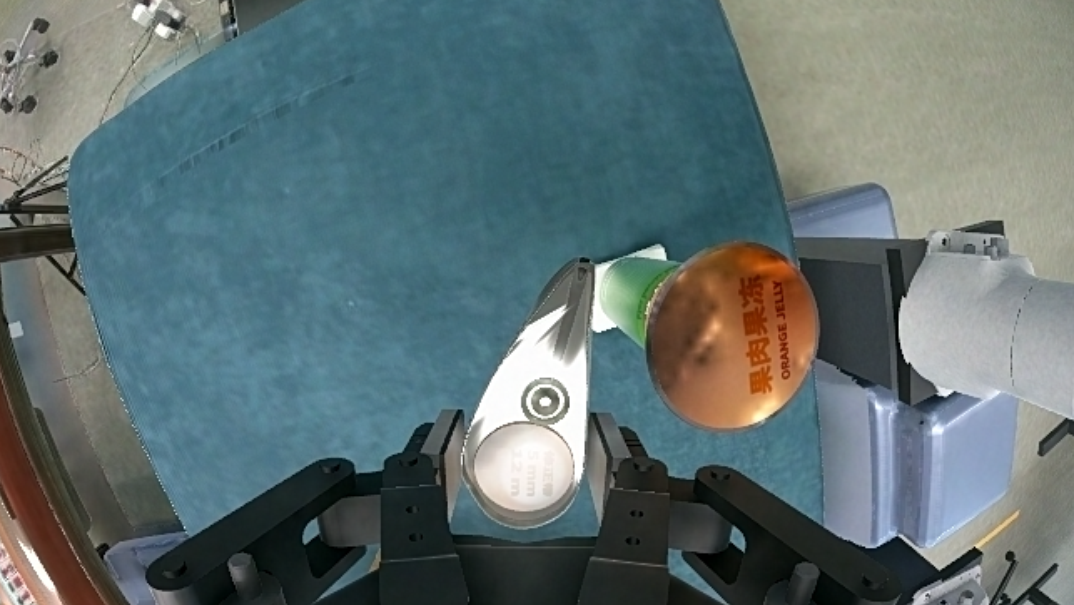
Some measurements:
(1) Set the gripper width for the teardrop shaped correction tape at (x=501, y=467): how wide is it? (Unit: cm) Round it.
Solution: 3 centimetres
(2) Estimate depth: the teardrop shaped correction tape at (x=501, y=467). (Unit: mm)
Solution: 150 millimetres
